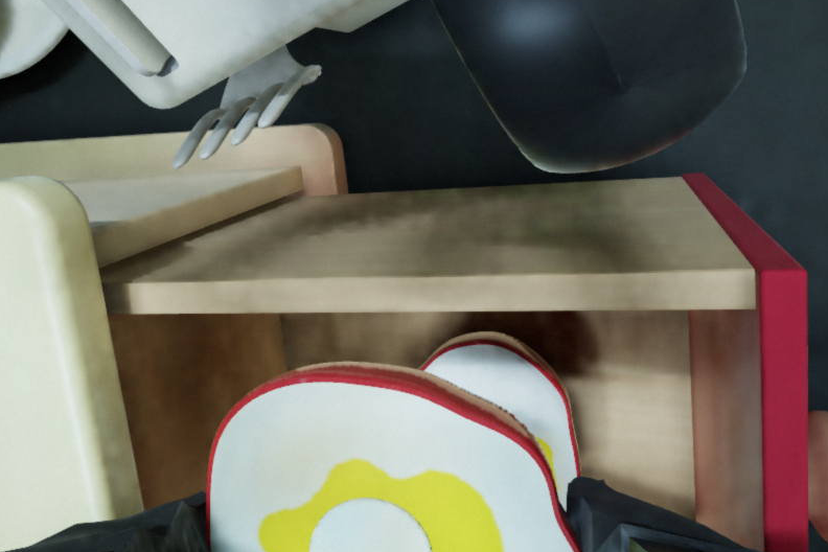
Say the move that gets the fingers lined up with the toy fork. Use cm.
2.2 centimeters left, 7.3 centimeters up

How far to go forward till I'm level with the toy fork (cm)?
1.0 centimeters

